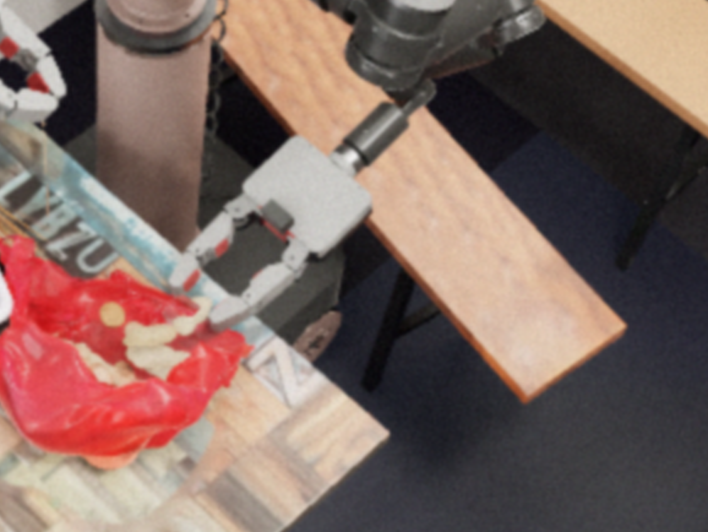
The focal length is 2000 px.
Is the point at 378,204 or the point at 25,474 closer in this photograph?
the point at 25,474

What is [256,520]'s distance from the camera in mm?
2468

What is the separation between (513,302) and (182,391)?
750 millimetres

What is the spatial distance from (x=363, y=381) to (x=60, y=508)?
3.275ft

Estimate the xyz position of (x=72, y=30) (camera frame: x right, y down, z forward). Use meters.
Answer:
(-0.529, -0.442, 3.727)

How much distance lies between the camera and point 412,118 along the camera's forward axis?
10.478ft

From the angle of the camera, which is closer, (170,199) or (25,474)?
(25,474)

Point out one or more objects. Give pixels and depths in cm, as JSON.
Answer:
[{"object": "red plastic bag", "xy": [123, 418], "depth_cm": 240.1}]

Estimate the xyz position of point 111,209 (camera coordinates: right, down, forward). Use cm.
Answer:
(-32.8, -7.6, 269.1)

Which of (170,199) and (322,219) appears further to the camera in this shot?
(170,199)

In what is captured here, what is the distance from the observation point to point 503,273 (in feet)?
10.02

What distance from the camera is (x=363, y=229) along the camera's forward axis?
140.01 inches

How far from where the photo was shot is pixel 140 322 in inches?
102.36

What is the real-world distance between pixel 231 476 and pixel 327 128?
2.722 ft

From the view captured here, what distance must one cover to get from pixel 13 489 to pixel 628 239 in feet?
4.67

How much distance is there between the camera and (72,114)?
3.62 metres

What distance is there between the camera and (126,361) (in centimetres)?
256.6

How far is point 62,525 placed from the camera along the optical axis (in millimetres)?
2434
